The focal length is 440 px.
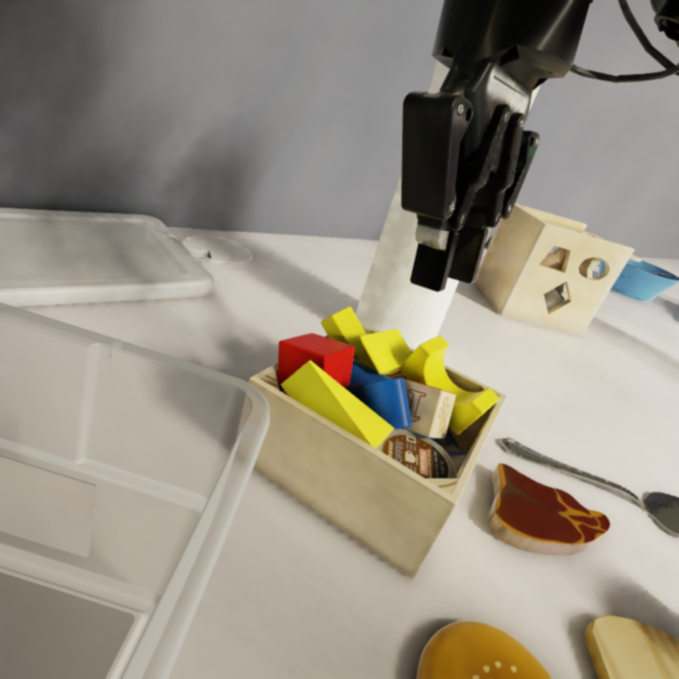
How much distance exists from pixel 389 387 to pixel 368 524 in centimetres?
7.7

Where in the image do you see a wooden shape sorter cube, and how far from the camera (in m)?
(521, 278), 0.635 m

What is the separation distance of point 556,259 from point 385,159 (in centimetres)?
33.9

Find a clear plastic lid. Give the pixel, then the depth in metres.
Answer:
(116, 270), 0.434 metres

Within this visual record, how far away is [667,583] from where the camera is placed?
29.3cm

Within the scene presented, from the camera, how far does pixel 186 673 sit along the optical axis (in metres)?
0.18

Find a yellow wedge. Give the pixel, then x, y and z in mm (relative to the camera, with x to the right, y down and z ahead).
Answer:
[314,380], at (-14, 22, 243)

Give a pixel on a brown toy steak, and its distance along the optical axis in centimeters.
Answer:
(550, 521), 29.5 centimeters

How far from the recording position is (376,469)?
233 mm

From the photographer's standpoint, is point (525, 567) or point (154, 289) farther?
point (154, 289)

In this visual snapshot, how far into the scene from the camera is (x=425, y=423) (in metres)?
0.27

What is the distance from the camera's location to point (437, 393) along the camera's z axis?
0.27 metres

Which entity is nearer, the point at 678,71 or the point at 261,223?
the point at 678,71

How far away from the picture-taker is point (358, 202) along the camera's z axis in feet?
2.52

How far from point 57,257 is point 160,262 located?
0.09 metres

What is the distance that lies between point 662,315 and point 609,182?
18.85 inches

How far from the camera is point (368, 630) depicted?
0.21 meters

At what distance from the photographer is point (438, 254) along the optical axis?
0.27m

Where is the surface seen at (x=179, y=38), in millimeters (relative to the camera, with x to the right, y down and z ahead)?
(-181, -339, 499)

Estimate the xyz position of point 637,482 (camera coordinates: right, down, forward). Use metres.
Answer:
(0.257, 0.123, 0.384)

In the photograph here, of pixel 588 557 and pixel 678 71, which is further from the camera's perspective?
pixel 678 71

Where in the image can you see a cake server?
[660, 507]
